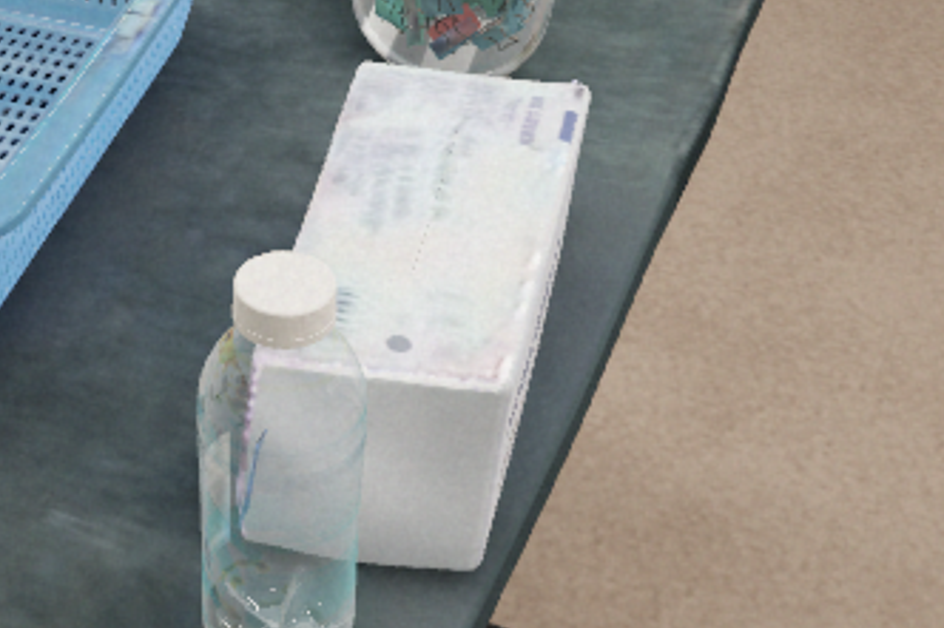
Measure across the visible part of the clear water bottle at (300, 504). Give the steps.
Actual size ~ 5.0 cm
Opposite edges: (202, 504), (361, 504)
Apparent size = 361 - 202 = 159 px
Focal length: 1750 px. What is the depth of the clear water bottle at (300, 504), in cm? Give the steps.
Distance = focal length * actual size / apparent size = 1750 * 5.0 / 159 = 55.0 cm
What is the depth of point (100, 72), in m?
0.701
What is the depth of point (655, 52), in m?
0.917
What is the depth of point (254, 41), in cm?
91.1
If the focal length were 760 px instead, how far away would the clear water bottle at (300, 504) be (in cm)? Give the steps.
Distance = focal length * actual size / apparent size = 760 * 5.0 / 159 = 23.9 cm
